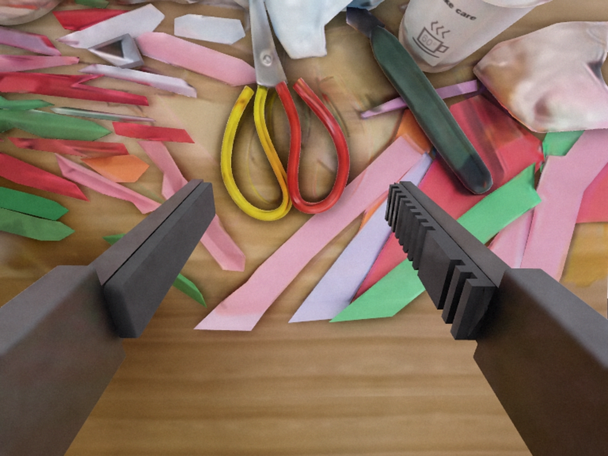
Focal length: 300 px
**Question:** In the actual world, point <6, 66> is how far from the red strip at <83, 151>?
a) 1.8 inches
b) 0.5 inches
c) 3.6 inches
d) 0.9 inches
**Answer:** c) 3.6 inches

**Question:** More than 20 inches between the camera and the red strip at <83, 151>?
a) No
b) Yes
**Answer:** a) No

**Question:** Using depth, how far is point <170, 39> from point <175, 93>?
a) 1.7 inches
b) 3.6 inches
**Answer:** a) 1.7 inches

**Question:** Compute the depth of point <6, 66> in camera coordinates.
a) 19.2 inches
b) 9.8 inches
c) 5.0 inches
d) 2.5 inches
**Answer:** b) 9.8 inches

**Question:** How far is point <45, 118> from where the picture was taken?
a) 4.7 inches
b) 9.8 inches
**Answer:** b) 9.8 inches

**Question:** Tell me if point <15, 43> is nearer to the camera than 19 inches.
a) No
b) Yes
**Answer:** b) Yes

